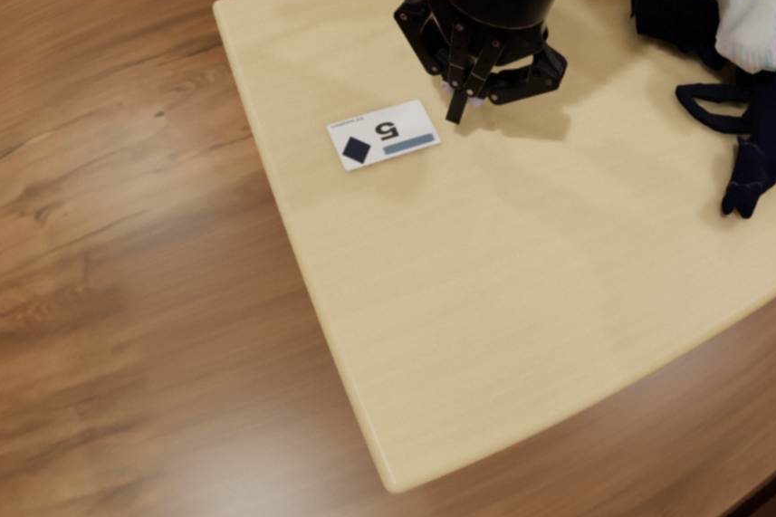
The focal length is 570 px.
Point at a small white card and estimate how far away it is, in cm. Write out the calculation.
Location: (410, 135)
Opposite edges: (336, 148), (429, 120)
Size in the image = √((429 - 336)² + (148 - 120)²) = 97 px
Physical size ≈ 8.5 cm
Distance = focal length · physical size / size in the image = 570 · 8.5 / 97 = 49.9 cm
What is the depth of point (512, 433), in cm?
37.6
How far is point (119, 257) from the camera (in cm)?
89.9
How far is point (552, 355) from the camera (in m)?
0.399
